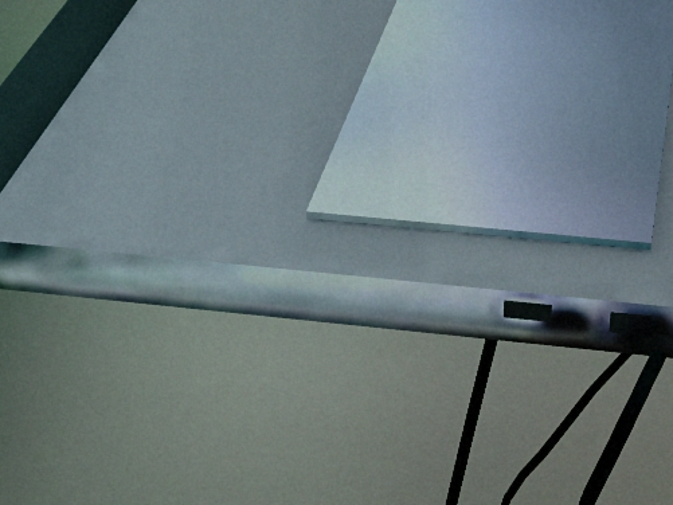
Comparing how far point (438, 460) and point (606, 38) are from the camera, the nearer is point (606, 38).
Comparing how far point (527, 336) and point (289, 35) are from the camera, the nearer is point (527, 336).
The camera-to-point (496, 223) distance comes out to 62.3 cm.
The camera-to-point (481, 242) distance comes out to 62.0 cm.
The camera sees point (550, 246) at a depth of 61.7 cm.
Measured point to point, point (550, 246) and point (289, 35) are 18.2 cm apart.
